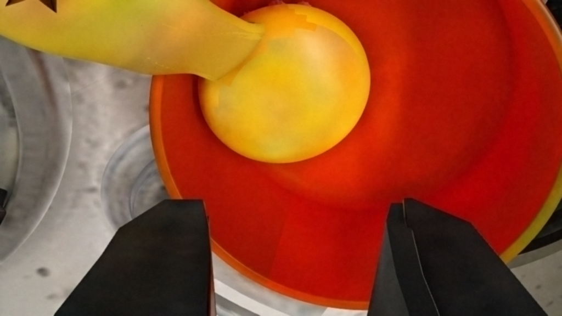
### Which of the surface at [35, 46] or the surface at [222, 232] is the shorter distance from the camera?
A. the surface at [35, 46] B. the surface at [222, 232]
A. the surface at [35, 46]

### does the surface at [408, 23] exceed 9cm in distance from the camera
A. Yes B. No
A. Yes

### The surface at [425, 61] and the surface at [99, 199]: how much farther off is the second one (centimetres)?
2.7cm.

